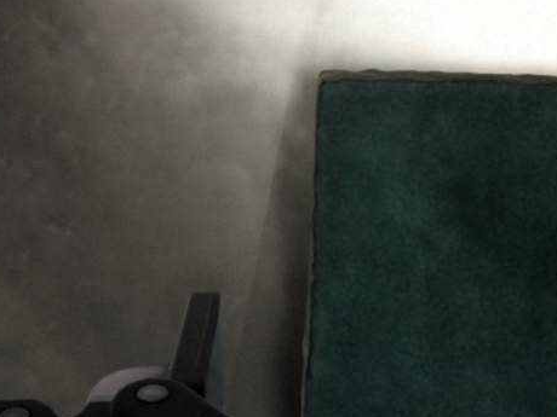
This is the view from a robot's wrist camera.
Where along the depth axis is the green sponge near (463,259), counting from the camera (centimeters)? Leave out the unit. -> 19.8
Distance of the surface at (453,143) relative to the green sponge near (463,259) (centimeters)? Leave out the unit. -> 3.1
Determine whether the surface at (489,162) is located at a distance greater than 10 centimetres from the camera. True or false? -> True
